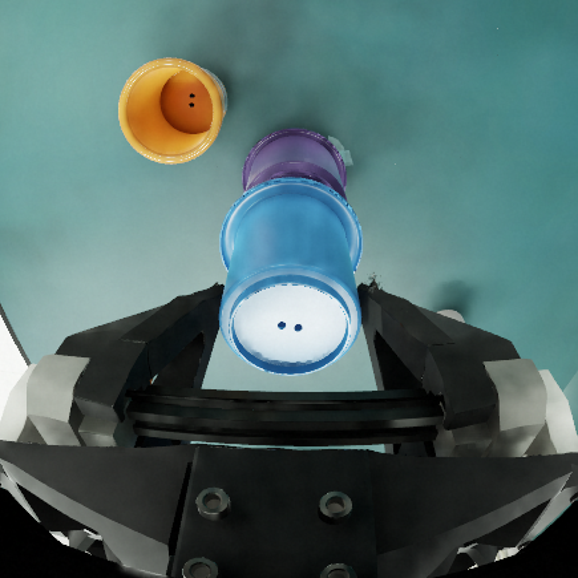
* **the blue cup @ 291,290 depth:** 0.14 metres
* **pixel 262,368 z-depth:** 0.15 metres
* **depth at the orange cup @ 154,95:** 0.22 metres
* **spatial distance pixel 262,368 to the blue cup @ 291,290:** 0.04 metres
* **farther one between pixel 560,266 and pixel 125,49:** pixel 560,266
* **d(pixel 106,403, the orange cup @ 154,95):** 0.21 metres
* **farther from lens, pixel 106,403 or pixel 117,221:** pixel 117,221
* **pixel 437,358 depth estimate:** 0.09 metres
